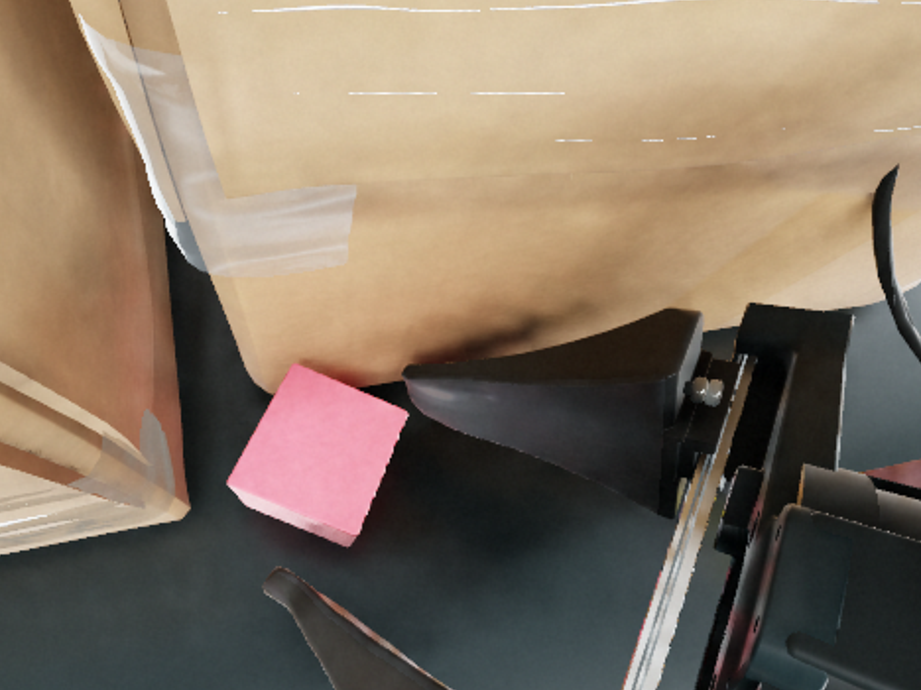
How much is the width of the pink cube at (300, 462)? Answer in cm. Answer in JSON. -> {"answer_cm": 3.4}
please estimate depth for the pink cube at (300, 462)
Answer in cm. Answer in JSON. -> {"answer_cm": 12.5}
